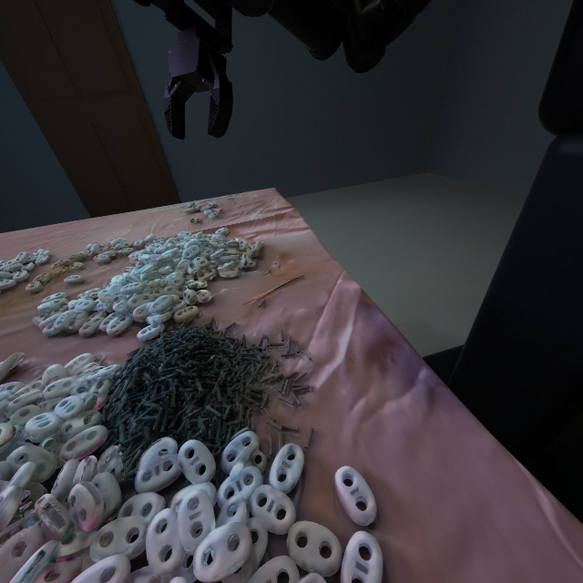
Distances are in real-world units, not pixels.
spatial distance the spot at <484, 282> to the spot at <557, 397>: 124.3 cm
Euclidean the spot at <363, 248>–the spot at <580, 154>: 158.7 cm
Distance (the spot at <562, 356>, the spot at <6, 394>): 57.3 cm
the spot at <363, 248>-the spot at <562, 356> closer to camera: the spot at <562, 356>
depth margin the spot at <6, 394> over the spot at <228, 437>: 3.3 cm
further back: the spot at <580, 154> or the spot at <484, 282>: the spot at <484, 282>
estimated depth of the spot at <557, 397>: 35.4 cm
